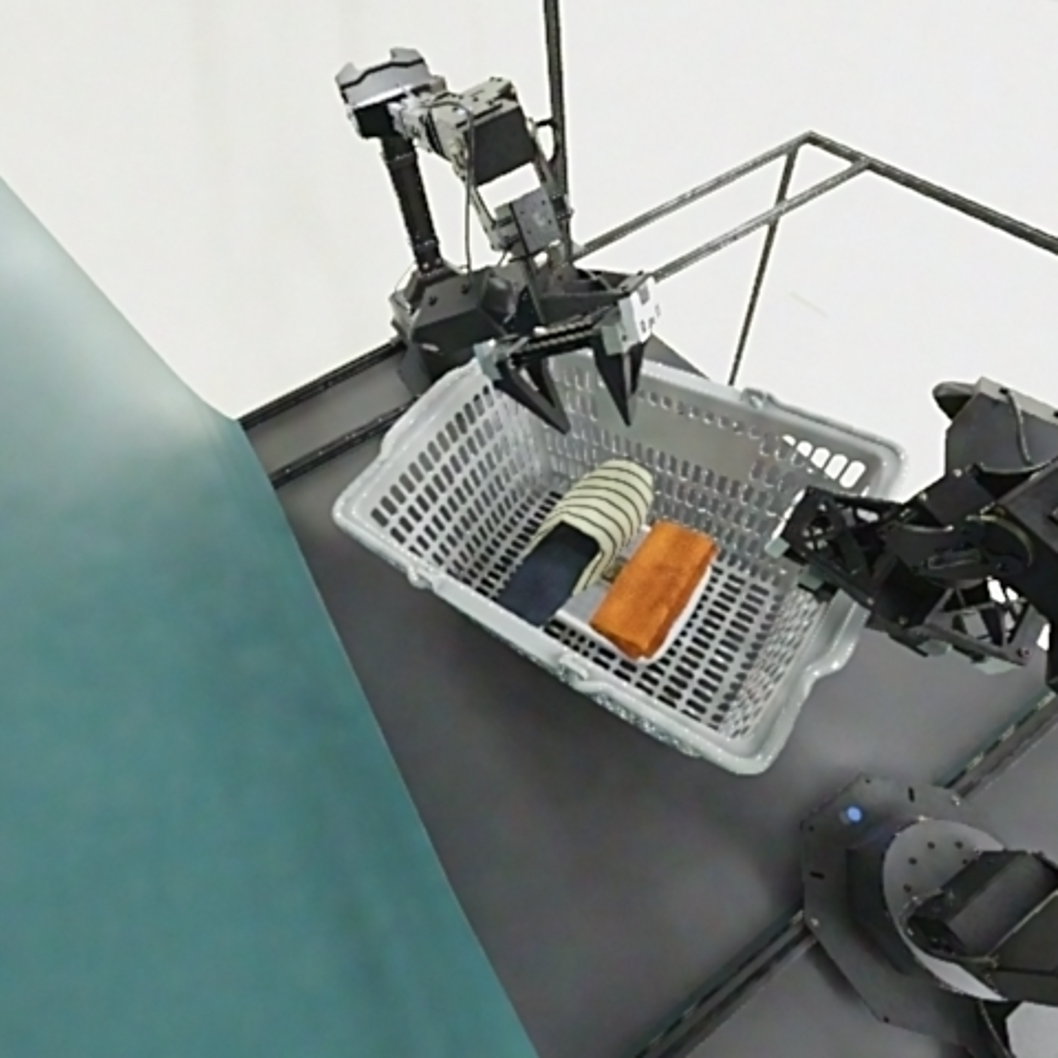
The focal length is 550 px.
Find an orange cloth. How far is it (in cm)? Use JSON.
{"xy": [638, 596], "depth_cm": 60.2}
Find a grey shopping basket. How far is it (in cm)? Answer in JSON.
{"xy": [772, 732], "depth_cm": 37.9}
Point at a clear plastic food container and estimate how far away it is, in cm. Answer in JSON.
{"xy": [585, 609], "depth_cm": 63.1}
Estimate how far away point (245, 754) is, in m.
0.39
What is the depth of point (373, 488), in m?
0.58
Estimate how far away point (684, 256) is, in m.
1.07
